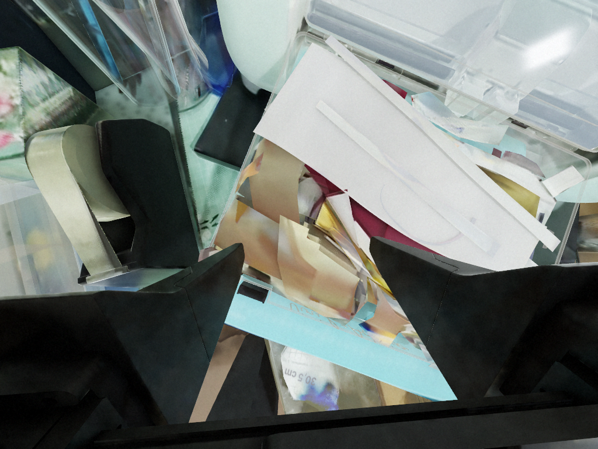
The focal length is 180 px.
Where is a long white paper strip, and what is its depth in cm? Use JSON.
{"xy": [501, 197], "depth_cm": 17.3}
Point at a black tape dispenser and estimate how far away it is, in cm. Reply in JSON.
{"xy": [101, 197], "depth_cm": 15.3}
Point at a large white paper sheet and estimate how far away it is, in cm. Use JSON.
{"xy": [302, 124], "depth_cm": 16.6}
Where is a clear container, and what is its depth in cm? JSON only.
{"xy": [80, 27], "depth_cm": 16.4}
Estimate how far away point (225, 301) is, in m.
0.082
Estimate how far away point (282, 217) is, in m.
0.166
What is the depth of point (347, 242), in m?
0.175
